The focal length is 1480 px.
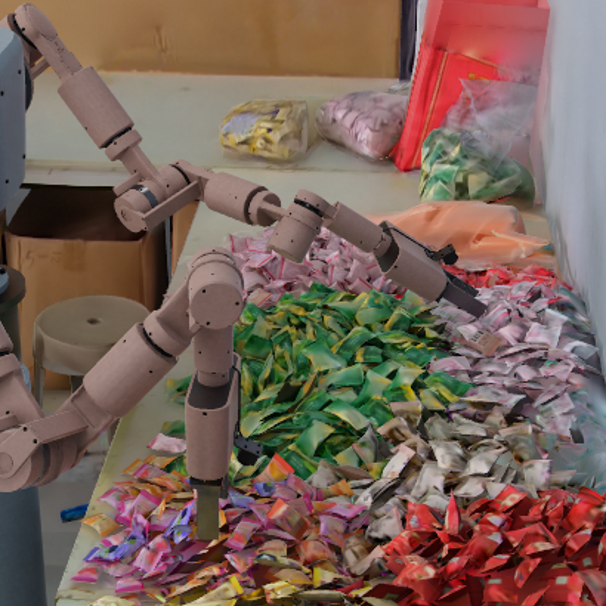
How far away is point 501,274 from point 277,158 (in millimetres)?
888

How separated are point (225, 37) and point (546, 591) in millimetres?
2507

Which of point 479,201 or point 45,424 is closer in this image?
point 45,424

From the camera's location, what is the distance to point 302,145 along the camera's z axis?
340.7 centimetres

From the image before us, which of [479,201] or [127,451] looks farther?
[479,201]

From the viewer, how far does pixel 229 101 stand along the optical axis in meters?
3.821

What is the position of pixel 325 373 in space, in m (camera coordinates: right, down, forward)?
(0.036, 0.109, 2.329)

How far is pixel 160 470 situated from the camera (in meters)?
2.165

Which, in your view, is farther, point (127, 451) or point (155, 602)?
point (127, 451)

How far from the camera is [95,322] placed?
10.914 ft

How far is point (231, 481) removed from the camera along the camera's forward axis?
212.3cm

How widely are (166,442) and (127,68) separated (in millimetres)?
2014

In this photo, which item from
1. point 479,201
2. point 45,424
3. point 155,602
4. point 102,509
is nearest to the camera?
point 45,424

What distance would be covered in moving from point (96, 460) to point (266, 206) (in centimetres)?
147.7

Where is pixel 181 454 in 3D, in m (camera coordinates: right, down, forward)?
(-0.183, 0.226, 2.236)

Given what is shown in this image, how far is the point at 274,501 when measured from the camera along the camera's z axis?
6.783 ft

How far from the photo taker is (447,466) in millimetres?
2031

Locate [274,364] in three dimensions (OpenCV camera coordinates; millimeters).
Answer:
(-46, 97, 2367)

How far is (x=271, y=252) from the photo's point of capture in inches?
108.24

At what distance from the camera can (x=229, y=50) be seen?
4.002 m

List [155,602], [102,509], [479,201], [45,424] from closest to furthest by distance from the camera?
[45,424] → [155,602] → [102,509] → [479,201]

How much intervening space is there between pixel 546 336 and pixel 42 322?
1.352 metres

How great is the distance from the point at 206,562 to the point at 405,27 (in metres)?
2.210
